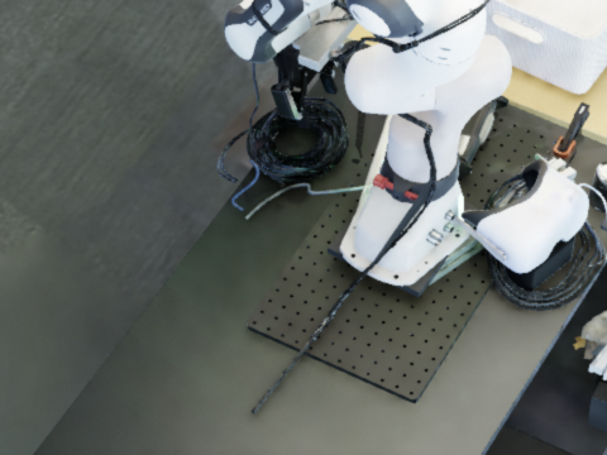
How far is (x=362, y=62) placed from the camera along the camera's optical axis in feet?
13.074

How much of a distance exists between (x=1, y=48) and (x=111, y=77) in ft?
0.850

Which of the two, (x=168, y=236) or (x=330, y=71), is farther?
(x=168, y=236)

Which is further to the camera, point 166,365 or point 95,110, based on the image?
point 95,110

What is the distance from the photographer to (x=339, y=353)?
4.168 meters

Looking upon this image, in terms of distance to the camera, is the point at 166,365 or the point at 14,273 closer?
the point at 166,365

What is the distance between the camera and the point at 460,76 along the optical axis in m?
3.990

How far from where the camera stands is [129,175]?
5587mm

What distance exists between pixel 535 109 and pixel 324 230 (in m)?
0.543

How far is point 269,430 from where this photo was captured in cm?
408.8

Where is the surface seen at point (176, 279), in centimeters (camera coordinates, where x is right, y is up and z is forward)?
(-20.6, -8.5, 427.2)

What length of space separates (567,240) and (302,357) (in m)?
0.468

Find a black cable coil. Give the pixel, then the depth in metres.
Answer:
[291,166], 4.395 metres

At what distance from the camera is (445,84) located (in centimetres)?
399.0

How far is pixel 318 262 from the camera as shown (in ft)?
14.052

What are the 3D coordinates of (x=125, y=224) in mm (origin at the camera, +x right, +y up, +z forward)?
(-370, 7, 5502)

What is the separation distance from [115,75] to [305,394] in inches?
70.37

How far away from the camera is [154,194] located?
5555 millimetres
